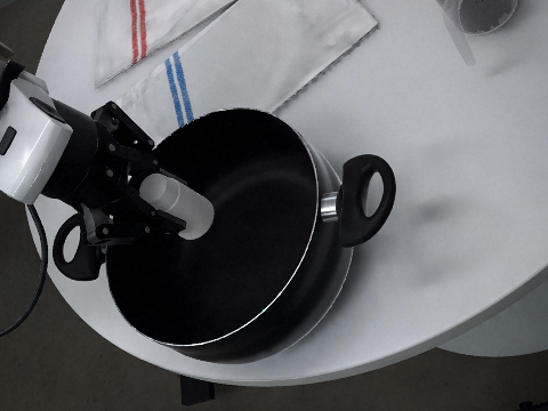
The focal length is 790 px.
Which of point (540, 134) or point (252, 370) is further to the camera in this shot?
point (252, 370)

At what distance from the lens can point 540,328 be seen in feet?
4.43

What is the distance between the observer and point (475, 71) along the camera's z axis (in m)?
0.78

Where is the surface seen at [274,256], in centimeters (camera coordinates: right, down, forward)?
(0.1, 5.2, 80.9)

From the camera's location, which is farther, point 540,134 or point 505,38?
point 505,38

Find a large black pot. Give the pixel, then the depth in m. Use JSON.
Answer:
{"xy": [293, 243], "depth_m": 0.804}

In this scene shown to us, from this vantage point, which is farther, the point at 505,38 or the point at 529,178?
the point at 505,38

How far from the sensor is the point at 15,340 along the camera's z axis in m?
2.00

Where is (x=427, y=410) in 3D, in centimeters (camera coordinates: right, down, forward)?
(26.9, 35.9, 139.0)

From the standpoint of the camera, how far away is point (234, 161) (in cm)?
86.7

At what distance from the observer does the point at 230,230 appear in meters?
0.85

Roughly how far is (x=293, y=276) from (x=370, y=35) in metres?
0.33

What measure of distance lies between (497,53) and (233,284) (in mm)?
351

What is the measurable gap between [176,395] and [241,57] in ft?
3.08

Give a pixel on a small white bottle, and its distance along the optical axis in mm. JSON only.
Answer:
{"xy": [191, 208], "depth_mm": 709}

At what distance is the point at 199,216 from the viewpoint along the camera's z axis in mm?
719

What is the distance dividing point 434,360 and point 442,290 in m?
0.75

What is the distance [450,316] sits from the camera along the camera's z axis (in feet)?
2.28

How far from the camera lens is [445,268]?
0.71 metres
